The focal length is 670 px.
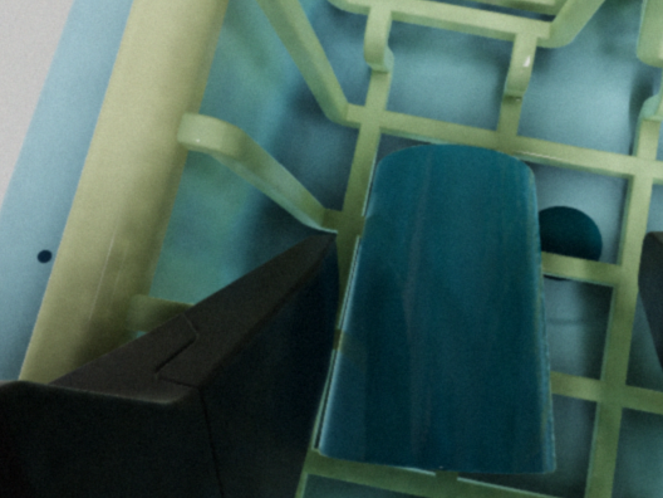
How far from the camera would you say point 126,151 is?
0.296 ft

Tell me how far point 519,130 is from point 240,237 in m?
0.067

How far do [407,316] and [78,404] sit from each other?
0.065 metres

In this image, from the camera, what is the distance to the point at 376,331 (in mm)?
108

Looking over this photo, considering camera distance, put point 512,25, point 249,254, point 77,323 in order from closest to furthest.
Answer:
point 77,323
point 512,25
point 249,254

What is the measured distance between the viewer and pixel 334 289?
0.357ft

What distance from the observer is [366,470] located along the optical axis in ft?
0.450

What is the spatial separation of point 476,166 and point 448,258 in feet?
0.057

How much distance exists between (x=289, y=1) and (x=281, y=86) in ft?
0.144

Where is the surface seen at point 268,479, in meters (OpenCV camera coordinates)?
(-0.007, 0.027, 0.081)

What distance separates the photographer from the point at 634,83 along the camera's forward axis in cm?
14.7

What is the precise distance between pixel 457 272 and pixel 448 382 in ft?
0.057

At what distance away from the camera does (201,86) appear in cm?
9.7

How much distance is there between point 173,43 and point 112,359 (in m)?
0.044

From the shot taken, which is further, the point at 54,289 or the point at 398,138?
the point at 398,138

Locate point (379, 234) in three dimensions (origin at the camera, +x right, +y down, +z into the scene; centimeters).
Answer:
(0.9, -0.3, 11.5)

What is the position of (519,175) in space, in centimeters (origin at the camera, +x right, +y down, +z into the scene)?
(3.3, -1.3, 11.5)

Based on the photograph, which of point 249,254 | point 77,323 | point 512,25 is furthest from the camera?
point 249,254

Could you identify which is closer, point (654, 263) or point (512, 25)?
point (654, 263)

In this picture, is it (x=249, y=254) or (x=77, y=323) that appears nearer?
(x=77, y=323)

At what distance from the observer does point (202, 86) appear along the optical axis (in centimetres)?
9.7

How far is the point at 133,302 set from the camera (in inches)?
3.55

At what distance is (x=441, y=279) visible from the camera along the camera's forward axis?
0.106 meters
